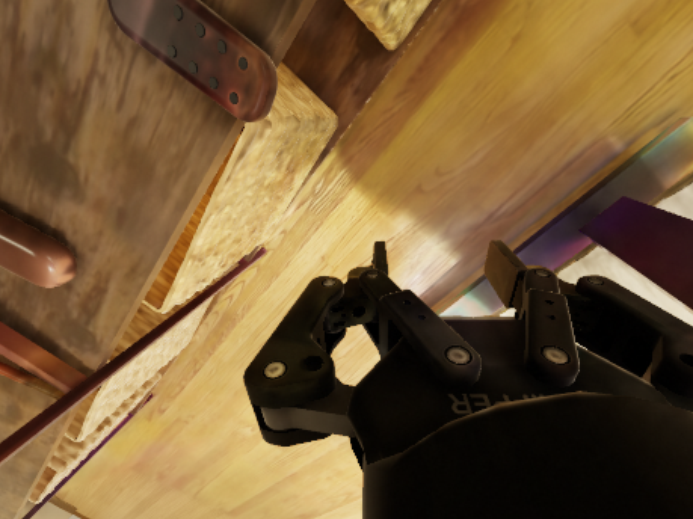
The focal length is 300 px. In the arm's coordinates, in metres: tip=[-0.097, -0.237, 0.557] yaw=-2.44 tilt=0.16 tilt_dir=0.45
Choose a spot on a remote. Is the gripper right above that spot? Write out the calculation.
Remote: pixel (181, 32)
Spot straight below the gripper: (430, 160)
Error right in the picture ≈ -0.159 m
Error up in the picture ≈ 0.119 m
Picture right, in the arm's axes = (cos(yaw), sin(yaw)) = (cos(-2.44), sin(-2.44)) = (-0.764, -0.645)
Picture up, in the arm's axes = (-sin(yaw), cos(yaw)) = (0.645, -0.764)
Move = error right × picture right + error up × picture up = -0.159 × (-0.764, -0.645) + 0.119 × (0.645, -0.764) = (0.198, 0.012) m
Goal = tip + move = (-0.097, -0.237) + (0.198, 0.012) = (0.101, -0.225) m
Length of the move = √(0.198² + 0.012²) = 0.198 m
Lined up (within 0.02 m)? 0.198 ≥ 0.02, so no
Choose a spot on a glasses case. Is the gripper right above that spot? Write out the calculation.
Glasses case: pixel (5, 248)
Spot straight below the gripper: (430, 160)
Error right in the picture ≈ -0.384 m
Error up in the picture ≈ -0.028 m
Picture right, in the arm's axes = (cos(yaw), sin(yaw)) = (cos(-2.44), sin(-2.44)) = (-0.764, -0.645)
Picture up, in the arm's axes = (-sin(yaw), cos(yaw)) = (0.645, -0.764)
Move = error right × picture right + error up × picture up = -0.384 × (-0.764, -0.645) + (-0.028) × (0.645, -0.764) = (0.275, 0.269) m
Goal = tip + move = (-0.097, -0.237) + (0.275, 0.269) = (0.178, 0.032) m
Length of the move = √(0.275² + 0.269²) = 0.385 m
Lined up (within 0.02 m)? 0.385 ≥ 0.02, so no
